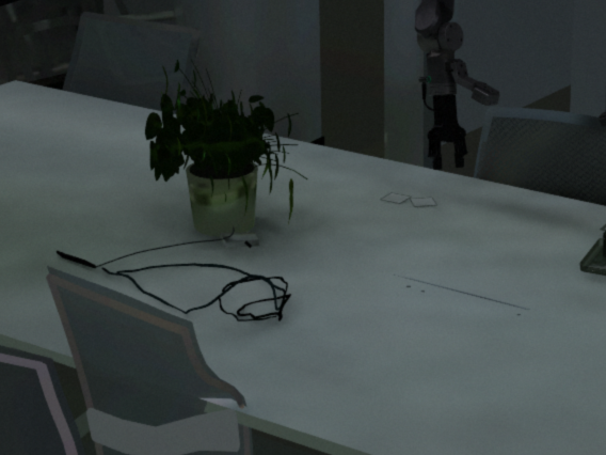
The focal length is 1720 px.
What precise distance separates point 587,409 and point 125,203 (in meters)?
1.275

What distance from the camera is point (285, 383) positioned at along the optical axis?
9.088 feet

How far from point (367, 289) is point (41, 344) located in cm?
60.5

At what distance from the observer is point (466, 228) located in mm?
3424

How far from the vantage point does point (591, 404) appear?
8.807 feet

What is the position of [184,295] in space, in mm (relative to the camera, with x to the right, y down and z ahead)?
(-216, 123, 3122)

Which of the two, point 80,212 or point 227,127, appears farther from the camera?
point 80,212

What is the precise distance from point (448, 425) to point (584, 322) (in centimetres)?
46.7

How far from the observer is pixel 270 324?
299.5cm

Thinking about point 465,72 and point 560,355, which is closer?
point 560,355

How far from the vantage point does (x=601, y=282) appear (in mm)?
3148

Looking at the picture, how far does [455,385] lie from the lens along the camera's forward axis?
2.756 meters

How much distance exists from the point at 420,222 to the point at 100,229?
0.643 meters

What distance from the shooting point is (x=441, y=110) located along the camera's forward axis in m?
3.478

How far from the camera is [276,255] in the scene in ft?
10.822

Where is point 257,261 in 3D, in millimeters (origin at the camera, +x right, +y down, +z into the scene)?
(-86, 64, 3274)

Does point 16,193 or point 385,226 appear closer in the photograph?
point 385,226
